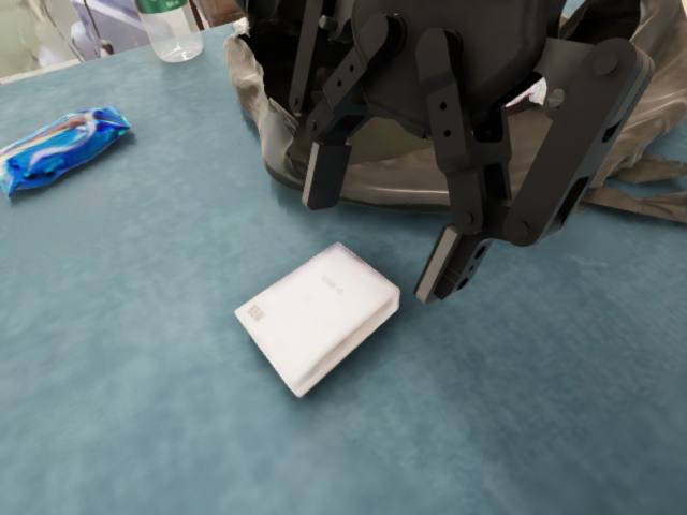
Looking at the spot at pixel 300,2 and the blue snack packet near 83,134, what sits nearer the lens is the spot at pixel 300,2.
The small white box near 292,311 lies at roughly one hundred ninety-two millimetres from the camera.
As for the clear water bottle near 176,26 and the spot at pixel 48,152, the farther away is the clear water bottle near 176,26.
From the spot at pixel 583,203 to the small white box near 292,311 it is two hundred fifteen millimetres.
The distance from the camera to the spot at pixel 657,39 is three hundred seventeen millimetres.
